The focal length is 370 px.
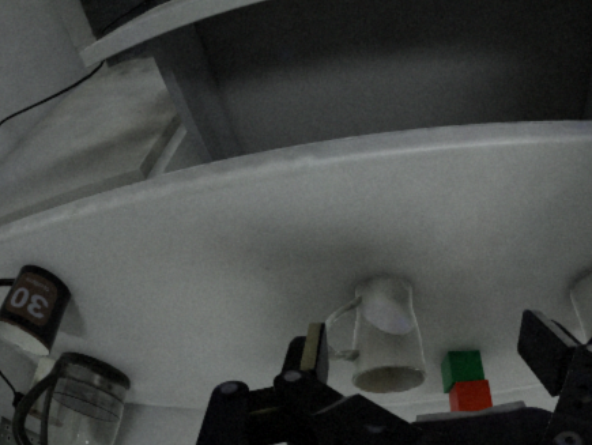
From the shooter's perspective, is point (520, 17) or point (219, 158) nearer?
point (520, 17)

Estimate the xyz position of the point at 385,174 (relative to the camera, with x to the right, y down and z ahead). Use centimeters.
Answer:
(6.9, -3.7, 27.9)

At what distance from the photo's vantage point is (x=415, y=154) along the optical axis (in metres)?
0.263

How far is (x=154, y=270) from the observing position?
39.4 cm

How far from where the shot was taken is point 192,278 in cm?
39.8

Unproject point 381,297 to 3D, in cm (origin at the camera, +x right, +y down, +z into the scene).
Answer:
(8.3, 7.2, 34.7)

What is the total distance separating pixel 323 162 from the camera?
0.279 metres

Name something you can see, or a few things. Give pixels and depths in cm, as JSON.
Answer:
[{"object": "glass container", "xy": [89, 413], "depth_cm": 55.1}, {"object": "dark mug", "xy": [34, 302], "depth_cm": 38.3}, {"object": "green cube", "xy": [462, 364], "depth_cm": 45.8}, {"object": "white mug", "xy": [395, 351], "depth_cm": 29.7}]

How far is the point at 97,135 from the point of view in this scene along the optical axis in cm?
52.0

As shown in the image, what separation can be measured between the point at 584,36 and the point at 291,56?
364 mm

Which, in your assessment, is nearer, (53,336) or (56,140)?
(53,336)

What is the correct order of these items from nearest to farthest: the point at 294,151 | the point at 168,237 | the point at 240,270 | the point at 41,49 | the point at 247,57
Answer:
the point at 294,151 < the point at 168,237 < the point at 240,270 < the point at 247,57 < the point at 41,49

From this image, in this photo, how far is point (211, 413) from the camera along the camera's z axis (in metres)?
0.089

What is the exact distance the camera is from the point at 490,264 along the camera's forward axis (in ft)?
1.112

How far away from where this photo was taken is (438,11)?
0.346 meters

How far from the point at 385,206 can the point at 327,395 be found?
0.228 meters

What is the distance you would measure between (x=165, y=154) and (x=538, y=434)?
442 mm

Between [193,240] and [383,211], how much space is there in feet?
0.593
